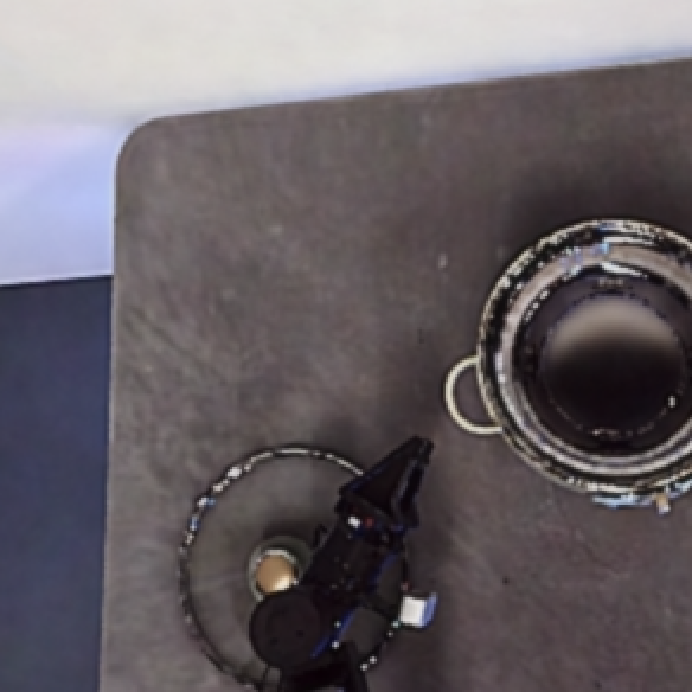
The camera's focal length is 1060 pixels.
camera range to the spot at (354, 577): 93.3cm
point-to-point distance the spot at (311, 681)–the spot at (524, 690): 22.2cm
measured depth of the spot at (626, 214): 106.1cm
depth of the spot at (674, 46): 105.1cm
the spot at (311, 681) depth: 94.0cm
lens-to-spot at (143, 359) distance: 116.1cm
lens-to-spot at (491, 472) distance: 106.0cm
